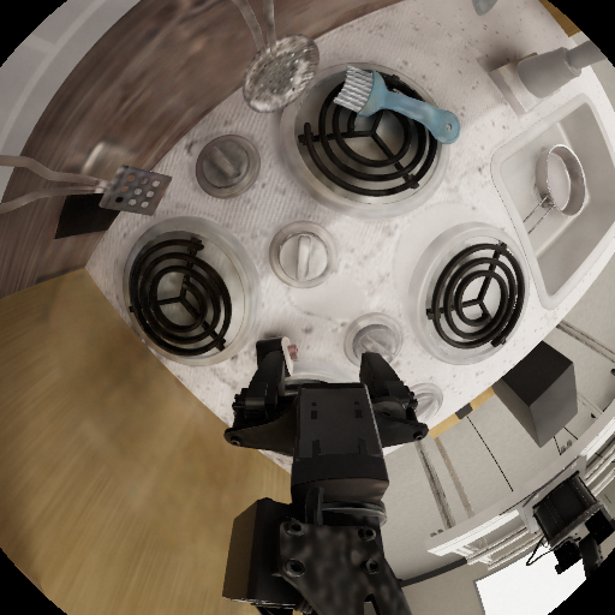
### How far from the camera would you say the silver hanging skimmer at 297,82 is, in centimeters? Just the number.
11.2

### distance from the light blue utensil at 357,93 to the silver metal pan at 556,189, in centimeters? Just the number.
31.5

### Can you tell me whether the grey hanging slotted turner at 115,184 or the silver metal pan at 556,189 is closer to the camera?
grey hanging slotted turner

